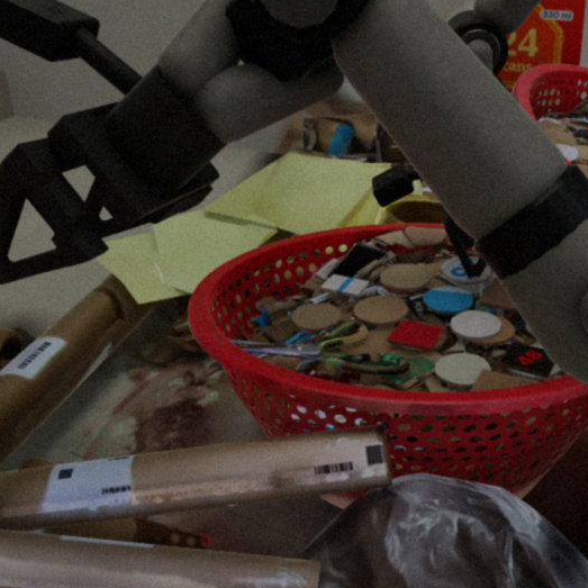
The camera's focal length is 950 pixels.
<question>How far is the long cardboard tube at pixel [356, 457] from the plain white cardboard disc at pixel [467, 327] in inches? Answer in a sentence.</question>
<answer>The actual distance between the long cardboard tube at pixel [356, 457] and the plain white cardboard disc at pixel [467, 327] is close to 11.1 inches.</answer>
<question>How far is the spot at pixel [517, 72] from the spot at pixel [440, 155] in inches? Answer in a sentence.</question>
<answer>The actual distance between the spot at pixel [517, 72] and the spot at pixel [440, 155] is close to 52.0 inches.</answer>
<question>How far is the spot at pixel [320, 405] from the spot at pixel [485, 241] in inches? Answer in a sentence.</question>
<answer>The actual distance between the spot at pixel [320, 405] and the spot at pixel [485, 241] is close to 15.4 inches.</answer>
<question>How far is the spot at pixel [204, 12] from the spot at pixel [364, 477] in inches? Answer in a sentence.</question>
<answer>The actual distance between the spot at pixel [204, 12] and the spot at pixel [364, 477] is close to 16.5 inches.</answer>
